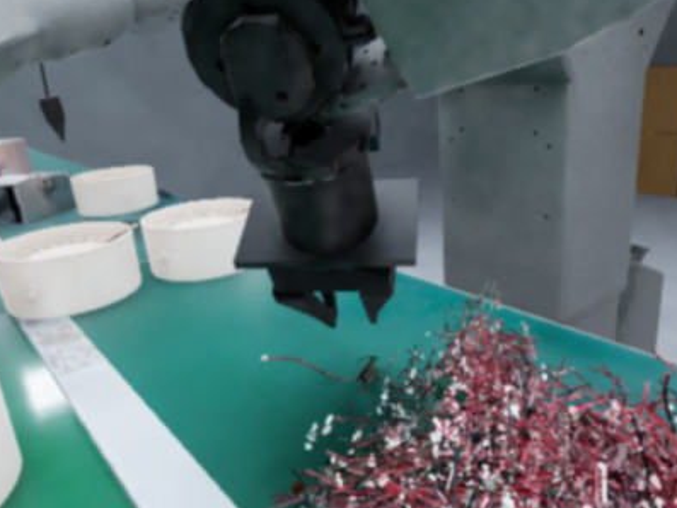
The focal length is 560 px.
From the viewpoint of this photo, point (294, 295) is 33 cm away.
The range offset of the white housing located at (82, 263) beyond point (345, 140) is 32 cm.
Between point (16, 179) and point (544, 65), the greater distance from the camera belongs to point (16, 179).
